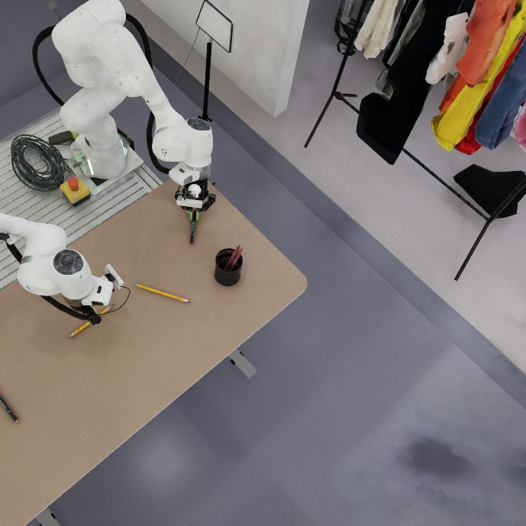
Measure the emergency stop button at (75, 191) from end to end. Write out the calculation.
Real size ≈ 8.5 cm
Endpoints: (66, 199), (84, 184)
Size in the image = sqrt((84 - 66)^2 + (199 - 184)^2) = 23 px
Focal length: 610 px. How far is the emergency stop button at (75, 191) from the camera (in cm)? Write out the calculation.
Distance = focal length * real size / size in the image = 610 * 8.5 / 23 = 225.4 cm
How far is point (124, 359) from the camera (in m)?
1.756
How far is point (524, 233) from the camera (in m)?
3.138
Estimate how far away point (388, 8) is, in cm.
233.5
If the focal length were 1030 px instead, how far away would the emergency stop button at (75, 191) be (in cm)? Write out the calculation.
Distance = focal length * real size / size in the image = 1030 * 8.5 / 23 = 380.7 cm
